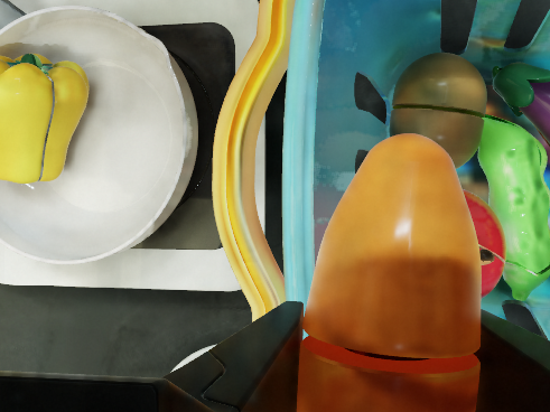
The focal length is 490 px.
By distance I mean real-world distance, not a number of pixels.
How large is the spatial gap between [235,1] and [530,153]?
0.517ft

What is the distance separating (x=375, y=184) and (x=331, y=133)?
0.072m

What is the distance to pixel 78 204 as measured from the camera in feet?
0.859

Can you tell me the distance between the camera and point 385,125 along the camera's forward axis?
0.235 meters

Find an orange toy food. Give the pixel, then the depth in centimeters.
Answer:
(379, 277), 8.1 centimeters

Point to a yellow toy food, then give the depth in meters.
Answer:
(25, 96), 0.213 meters

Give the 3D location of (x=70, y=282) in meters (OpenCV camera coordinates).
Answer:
(-0.106, 0.039, 0.269)

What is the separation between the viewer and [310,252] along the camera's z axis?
0.142 metres

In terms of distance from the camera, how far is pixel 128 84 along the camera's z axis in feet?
0.826

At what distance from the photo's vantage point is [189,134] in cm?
21.8

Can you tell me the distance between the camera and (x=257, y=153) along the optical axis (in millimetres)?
242

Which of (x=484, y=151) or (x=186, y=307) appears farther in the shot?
(x=186, y=307)

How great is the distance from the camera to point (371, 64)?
19.6cm

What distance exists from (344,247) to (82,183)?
208mm

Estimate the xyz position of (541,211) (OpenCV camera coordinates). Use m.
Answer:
(0.119, 0.002, 0.213)

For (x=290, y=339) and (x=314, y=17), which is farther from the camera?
(x=314, y=17)

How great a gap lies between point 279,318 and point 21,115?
174 millimetres

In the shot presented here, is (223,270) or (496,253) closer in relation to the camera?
(496,253)

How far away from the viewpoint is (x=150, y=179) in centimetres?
25.2
